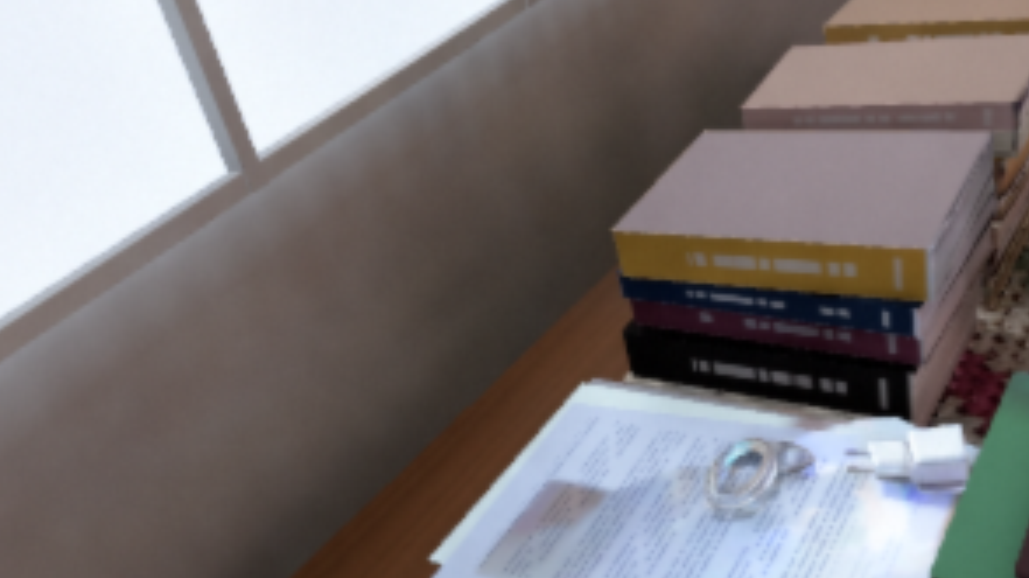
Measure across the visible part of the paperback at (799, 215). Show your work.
Actual size ≈ 24.3 cm
Opposite edges: (627, 215), (976, 215)
Size in pixels = 976 - 627 = 349 px
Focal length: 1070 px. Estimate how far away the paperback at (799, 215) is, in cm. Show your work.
Distance = focal length × actual size / size in pixels = 1070 × 24.3 / 349 = 74.5 cm
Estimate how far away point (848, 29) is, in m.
1.00
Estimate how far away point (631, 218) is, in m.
0.80
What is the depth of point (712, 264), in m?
0.76
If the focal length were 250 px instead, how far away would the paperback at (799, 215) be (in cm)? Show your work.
Distance = focal length × actual size / size in pixels = 250 × 24.3 / 349 = 17.4 cm
